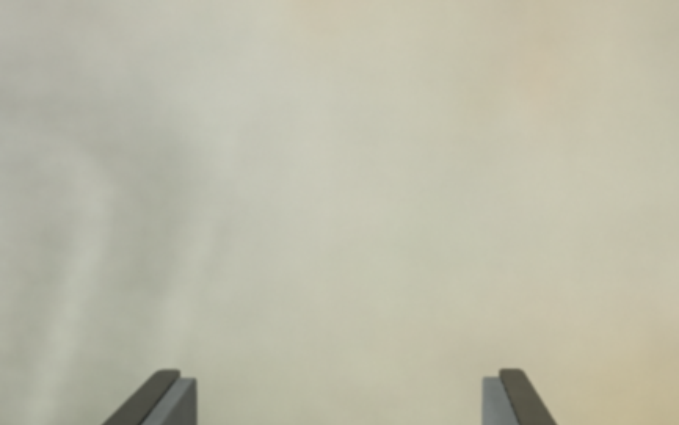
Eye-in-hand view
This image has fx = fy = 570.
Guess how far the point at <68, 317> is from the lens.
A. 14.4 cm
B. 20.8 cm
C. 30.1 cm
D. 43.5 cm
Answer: B
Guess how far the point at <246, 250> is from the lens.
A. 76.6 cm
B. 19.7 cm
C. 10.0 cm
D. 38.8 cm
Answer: B
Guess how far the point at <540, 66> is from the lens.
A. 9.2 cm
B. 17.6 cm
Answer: B
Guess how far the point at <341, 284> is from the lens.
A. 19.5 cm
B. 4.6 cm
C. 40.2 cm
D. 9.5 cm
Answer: A
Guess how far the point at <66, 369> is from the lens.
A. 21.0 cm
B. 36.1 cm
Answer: A
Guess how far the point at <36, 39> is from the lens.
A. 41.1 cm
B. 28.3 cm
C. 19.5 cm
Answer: C
